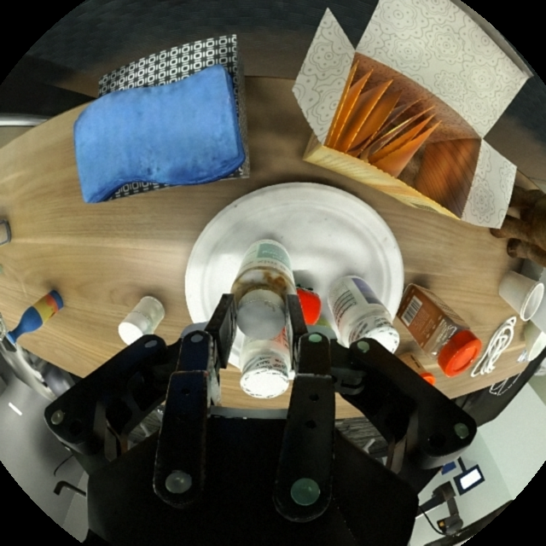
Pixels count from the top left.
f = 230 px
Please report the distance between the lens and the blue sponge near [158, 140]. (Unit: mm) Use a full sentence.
Measured from the camera, the blue sponge near [158, 140] is 101mm away.
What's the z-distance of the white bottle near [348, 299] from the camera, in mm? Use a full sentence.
Along the camera's viewing axis, the white bottle near [348, 299] is 185mm out.
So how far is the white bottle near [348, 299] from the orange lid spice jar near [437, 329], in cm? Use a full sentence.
The direct distance between the white bottle near [348, 299] and the orange lid spice jar near [437, 329] works out to 9.0cm.
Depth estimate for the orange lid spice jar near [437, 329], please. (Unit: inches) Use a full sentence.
The camera sees the orange lid spice jar near [437, 329] at a depth of 6.4in.
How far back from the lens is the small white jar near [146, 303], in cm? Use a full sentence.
The distance from the camera to the small white jar near [146, 303] is 21.9cm.
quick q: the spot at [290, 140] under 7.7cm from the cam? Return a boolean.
False
